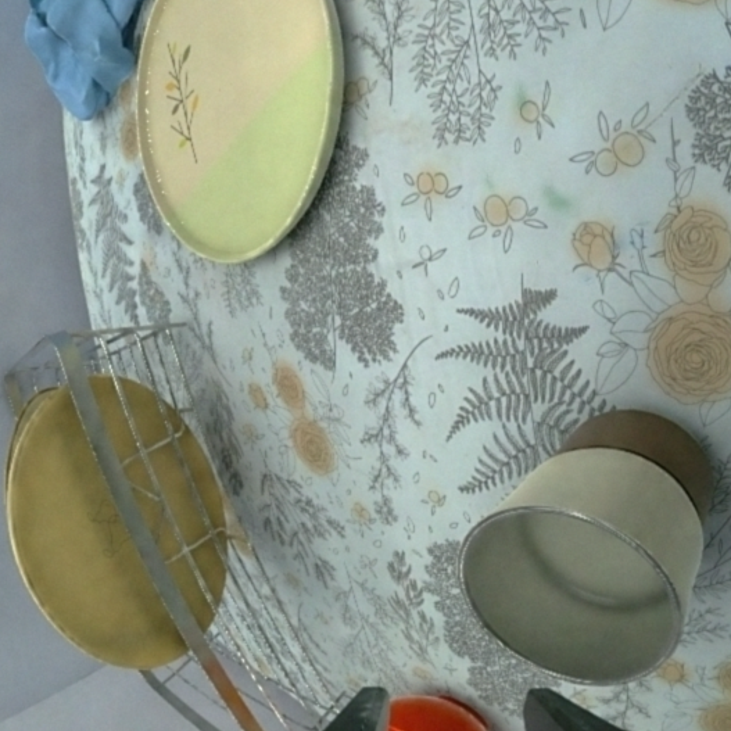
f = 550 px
Question: lateral offset of the beige plate at x=199, y=128 from the end effector's fingertips.
Answer: 14.7 cm left

Question: Should the jaws be shifted right to match up with the cup at x=570, y=573?
Answer: yes

Question: fingers to the metal wire dish rack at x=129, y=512 how far
Answer: 27.8 cm

Question: Please report the distance between the fingertips and the spot at x=415, y=33.
Answer: 23.6 cm

